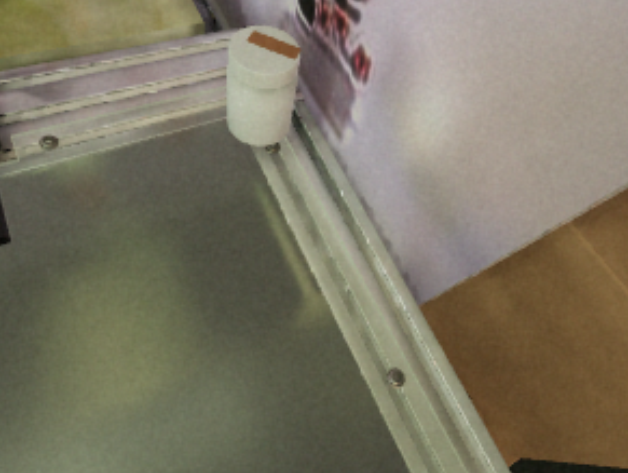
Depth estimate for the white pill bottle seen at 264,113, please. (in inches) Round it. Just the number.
11
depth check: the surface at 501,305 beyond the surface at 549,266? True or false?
true
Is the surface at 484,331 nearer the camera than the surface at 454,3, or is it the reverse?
surface at 454,3
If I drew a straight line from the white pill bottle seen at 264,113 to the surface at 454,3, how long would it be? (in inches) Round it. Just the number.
5
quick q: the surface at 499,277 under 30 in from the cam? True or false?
true
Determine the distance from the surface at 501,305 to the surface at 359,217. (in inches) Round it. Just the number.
10
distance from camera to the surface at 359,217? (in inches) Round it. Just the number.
13
